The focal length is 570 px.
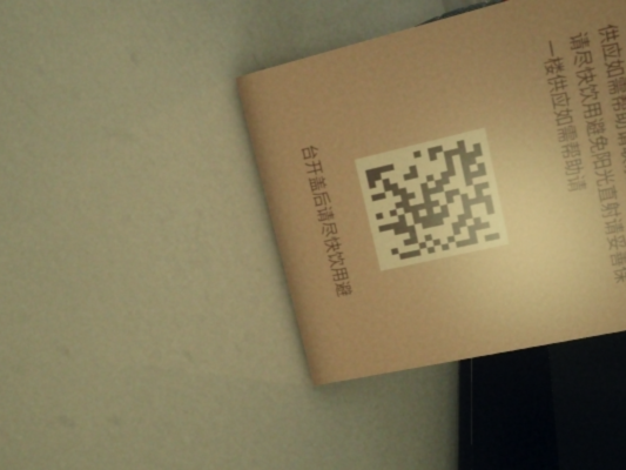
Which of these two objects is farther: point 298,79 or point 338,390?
point 338,390

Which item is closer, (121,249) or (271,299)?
(121,249)

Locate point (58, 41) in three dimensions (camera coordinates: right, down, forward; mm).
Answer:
(-52, -39, 117)

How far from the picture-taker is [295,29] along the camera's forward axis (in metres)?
0.214

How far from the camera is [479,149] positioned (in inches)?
6.42

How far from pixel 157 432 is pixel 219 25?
0.115 meters

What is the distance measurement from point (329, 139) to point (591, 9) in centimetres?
8.0

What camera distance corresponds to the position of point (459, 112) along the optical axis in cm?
16.2

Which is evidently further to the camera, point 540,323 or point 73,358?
point 540,323

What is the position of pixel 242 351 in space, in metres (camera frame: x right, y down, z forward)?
(-0.019, 0.031, 0.153)

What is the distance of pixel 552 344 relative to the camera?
29.7 cm

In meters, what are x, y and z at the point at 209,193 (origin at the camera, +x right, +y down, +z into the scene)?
(-0.028, -0.011, 0.152)

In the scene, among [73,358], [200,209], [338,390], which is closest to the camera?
[73,358]

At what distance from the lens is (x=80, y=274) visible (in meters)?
0.112

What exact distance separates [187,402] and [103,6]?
0.092 meters

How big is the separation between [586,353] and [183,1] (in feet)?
0.823

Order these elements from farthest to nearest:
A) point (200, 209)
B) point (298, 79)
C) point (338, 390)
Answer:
point (338, 390)
point (298, 79)
point (200, 209)

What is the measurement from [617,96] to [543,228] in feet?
0.134

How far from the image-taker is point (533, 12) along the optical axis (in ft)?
0.510

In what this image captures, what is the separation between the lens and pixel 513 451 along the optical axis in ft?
0.906

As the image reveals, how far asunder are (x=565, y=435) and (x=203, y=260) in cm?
21.3

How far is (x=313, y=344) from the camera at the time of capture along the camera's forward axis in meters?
0.180

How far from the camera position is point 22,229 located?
0.103 meters
